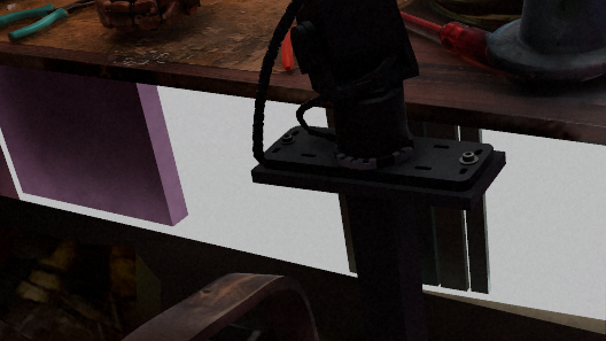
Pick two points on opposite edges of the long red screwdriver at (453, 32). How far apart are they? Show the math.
Actual size: about 3.1 cm
Edges: (448, 50), (457, 22)
Apparent size = sqrt((457 - 448)^2 + (50 - 22)^2) = 29 px
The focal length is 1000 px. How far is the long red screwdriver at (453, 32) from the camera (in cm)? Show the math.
Distance = focal length * actual size / apparent size = 1000 * 3.1 / 29 = 106.9 cm
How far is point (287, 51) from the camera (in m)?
1.104
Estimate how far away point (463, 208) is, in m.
0.816
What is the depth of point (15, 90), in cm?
250.1
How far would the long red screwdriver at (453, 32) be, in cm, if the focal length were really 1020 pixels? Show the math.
Distance = focal length * actual size / apparent size = 1020 * 3.1 / 29 = 109.0 cm
